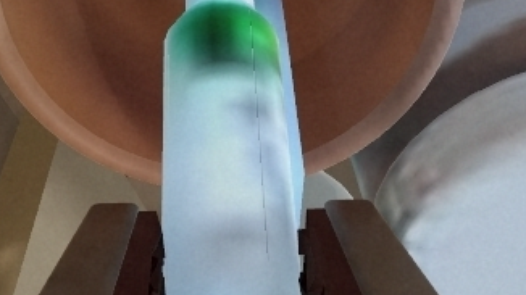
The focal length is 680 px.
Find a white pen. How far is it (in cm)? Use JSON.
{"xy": [228, 50], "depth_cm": 8.4}
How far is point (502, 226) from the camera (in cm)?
14.5
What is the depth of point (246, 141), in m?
0.08
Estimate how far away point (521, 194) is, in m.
0.14
